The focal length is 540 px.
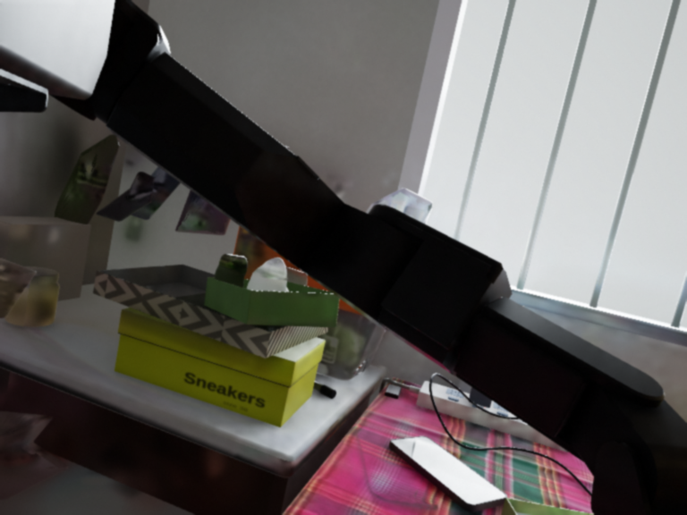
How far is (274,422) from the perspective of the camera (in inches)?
30.46

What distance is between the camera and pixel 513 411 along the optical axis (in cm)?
46.9

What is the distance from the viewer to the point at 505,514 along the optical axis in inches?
24.58

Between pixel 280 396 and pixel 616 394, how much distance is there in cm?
47.4

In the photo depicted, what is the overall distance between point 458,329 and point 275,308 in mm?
327

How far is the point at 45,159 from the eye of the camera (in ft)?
3.695

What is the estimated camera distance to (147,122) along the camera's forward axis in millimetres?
460

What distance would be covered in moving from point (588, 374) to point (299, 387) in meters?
0.487

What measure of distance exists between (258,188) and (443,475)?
463mm

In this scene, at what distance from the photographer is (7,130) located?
40.58 inches

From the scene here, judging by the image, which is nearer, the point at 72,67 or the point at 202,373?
the point at 72,67

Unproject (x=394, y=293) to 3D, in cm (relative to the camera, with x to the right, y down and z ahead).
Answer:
(4.7, 3.4, 50.5)

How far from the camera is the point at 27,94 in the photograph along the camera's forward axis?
0.371 metres

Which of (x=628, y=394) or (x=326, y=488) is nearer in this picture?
(x=628, y=394)

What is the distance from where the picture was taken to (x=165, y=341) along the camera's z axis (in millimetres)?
811

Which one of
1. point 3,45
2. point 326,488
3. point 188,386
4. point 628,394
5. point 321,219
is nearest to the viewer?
point 3,45

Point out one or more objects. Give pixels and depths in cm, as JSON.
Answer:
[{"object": "yellow cardboard box lid", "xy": [280, 368], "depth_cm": 76.3}, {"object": "green open carton", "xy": [291, 314], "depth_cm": 74.7}, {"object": "phone", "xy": [475, 496], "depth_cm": 67.5}, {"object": "patterned flat carton", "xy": [131, 284], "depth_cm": 84.5}]

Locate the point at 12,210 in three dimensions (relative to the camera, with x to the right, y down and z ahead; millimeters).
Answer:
(-666, -94, 1081)
